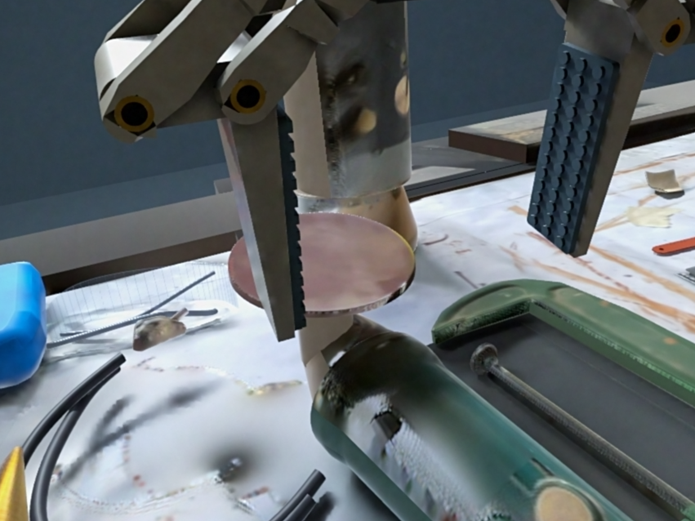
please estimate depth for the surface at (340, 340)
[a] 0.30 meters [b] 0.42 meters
[a] 0.30 meters
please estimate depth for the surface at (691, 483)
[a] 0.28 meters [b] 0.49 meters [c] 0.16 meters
[a] 0.28 meters
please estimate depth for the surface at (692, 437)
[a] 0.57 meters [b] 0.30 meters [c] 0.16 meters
[b] 0.30 meters
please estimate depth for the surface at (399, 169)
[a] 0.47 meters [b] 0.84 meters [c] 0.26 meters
[a] 0.47 meters
